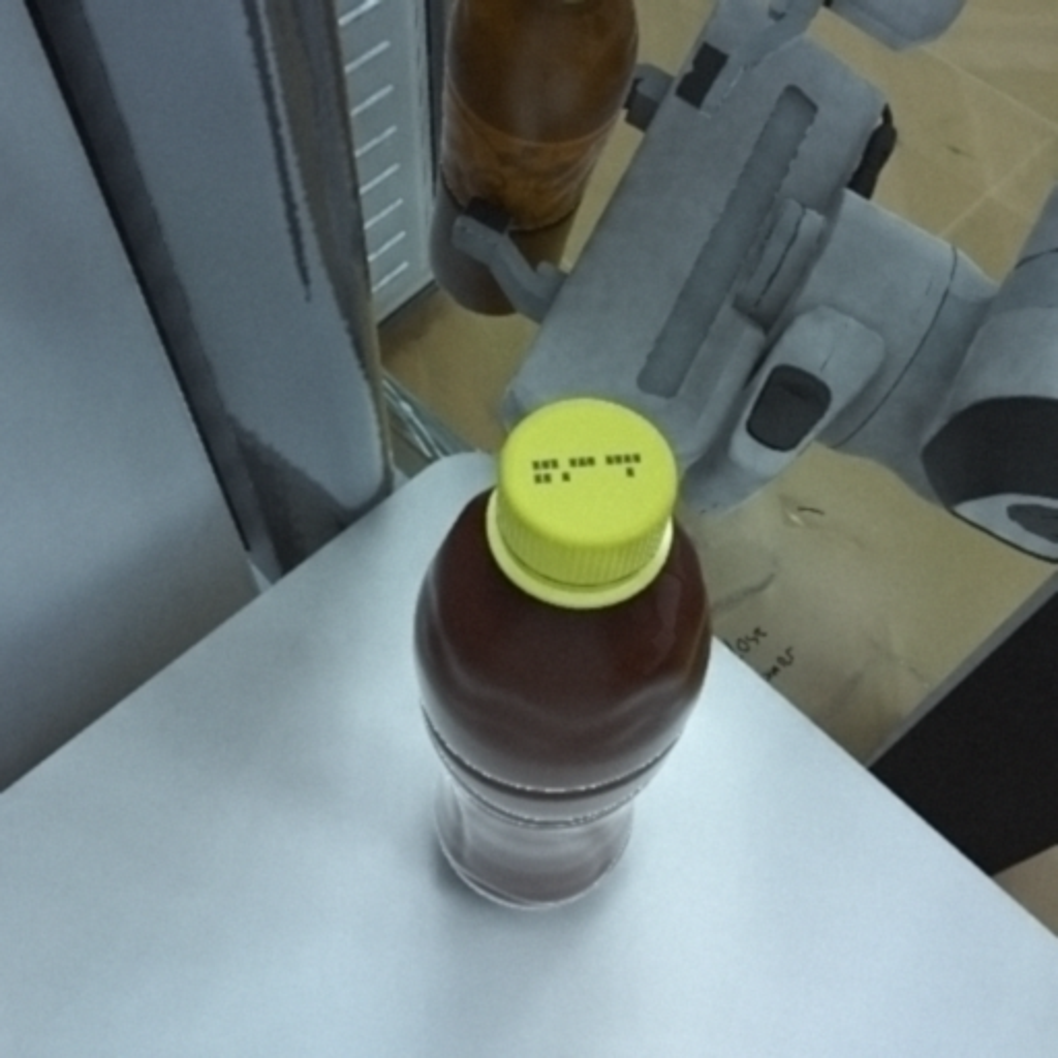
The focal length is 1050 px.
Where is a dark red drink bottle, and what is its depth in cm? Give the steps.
Location: (517, 782)
Opposite edges: (415, 683), (687, 724)
Span in the image = √((687 − 415)² + (724 − 683)²) = 275 px
Real span ≈ 5.7 cm
Depth = focal length × real span / span in the image = 1050 × 5.7 / 275 = 21.8 cm
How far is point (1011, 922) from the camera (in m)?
0.352
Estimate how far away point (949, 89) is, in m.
1.702
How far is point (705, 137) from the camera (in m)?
0.399
